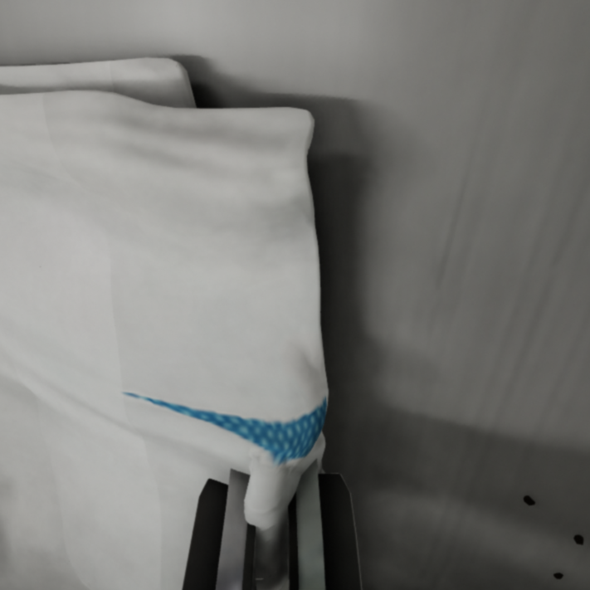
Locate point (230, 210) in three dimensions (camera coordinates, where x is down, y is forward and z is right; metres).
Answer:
(-0.014, 0.083, -0.011)

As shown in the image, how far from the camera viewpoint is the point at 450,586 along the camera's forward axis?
0.159 metres

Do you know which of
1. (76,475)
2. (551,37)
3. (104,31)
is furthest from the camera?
(76,475)

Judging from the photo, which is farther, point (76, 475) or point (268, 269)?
point (76, 475)

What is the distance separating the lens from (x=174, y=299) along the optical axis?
0.327 feet

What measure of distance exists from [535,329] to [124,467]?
104 mm

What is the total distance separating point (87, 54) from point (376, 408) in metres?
0.107

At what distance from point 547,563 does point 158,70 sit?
0.524 ft

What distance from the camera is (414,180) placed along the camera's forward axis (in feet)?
0.326

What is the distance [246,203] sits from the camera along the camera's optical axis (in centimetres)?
8.2

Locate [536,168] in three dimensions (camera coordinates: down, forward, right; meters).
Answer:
(-0.023, 0.092, 0.044)

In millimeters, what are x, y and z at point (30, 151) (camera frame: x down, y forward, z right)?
(-25, 88, -47)

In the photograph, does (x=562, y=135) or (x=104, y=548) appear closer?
(x=562, y=135)

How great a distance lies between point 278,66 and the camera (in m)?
0.096

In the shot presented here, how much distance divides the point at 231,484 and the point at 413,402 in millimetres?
50

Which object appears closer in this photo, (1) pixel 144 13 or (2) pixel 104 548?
(1) pixel 144 13

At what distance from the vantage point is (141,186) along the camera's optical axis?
0.270 feet

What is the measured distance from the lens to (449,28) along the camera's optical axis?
0.279 feet

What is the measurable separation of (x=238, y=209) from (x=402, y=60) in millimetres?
40

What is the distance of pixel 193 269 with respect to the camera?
9.7cm

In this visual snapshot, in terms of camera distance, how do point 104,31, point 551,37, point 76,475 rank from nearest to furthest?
point 551,37 < point 104,31 < point 76,475

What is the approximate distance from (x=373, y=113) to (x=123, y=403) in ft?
0.261

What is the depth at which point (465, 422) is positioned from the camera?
125mm
